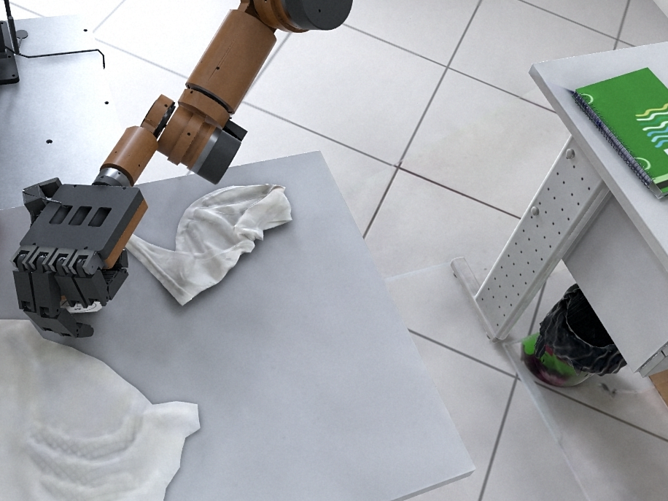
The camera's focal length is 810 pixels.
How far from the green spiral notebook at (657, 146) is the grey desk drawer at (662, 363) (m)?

roughly 0.4 meters

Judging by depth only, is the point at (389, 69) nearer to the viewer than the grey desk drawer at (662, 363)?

nope

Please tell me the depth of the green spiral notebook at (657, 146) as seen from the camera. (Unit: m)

roughly 1.5 meters

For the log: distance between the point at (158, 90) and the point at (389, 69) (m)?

roughly 0.7 meters

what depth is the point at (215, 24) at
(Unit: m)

roughly 2.6 meters

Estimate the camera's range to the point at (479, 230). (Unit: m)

roughly 2.3 meters

